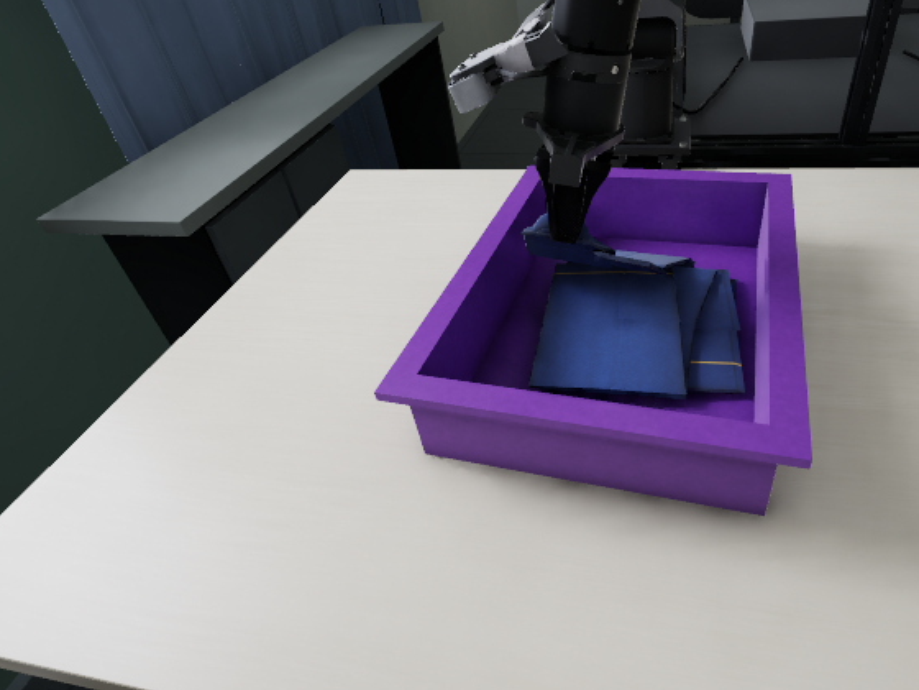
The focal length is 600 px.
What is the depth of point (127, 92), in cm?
113.8
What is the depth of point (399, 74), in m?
1.842
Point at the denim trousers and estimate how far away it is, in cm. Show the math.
Position in the image: (667, 299)
Endpoints: (548, 302), (736, 315)
Size in the image = sqrt((736 - 548)^2 + (315 - 302)^2) = 188 px
Actual size ≈ 16.8 cm
Depth = focal length * actual size / size in the image = 600 * 16.8 / 188 = 53.6 cm
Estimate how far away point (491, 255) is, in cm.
52.7
